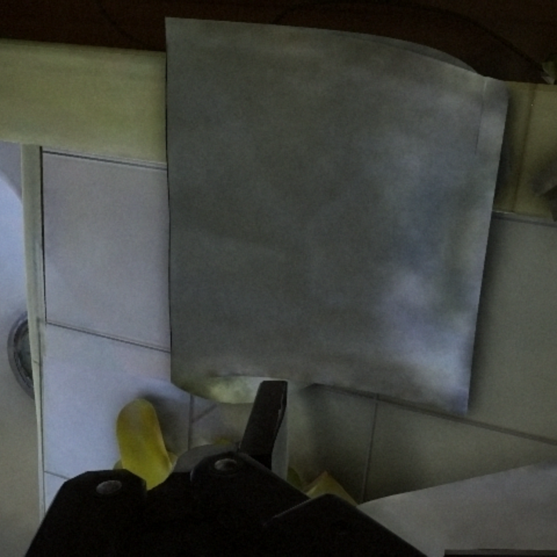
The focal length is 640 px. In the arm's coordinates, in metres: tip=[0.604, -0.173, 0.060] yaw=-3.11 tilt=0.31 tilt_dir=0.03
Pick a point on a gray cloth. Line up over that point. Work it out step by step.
Gray cloth: at (339, 252)
Going straight down, the gripper lands at: (497, 269)
Offset right in the picture ≈ -0.073 m
Offset up in the picture ≈ 0.007 m
Picture right, in the arm's axes = (cos(yaw), sin(yaw)) = (cos(-3.11), sin(-3.11)) = (-1.000, -0.032)
Picture up, in the arm's axes = (-sin(yaw), cos(yaw)) = (0.032, -1.000)
Move = offset right * picture right + offset up * picture up = -0.073 * (-1.000, -0.032) + 0.007 * (0.032, -1.000) = (0.073, -0.005) m
Goal = tip + move = (0.604, -0.173) + (0.073, -0.005) = (0.677, -0.178) m
Length of the move = sqrt(0.073^2 + (-0.005)^2) = 0.073 m
Lined up to begin with (within 0.02 m)? 0.073 >= 0.02, so no
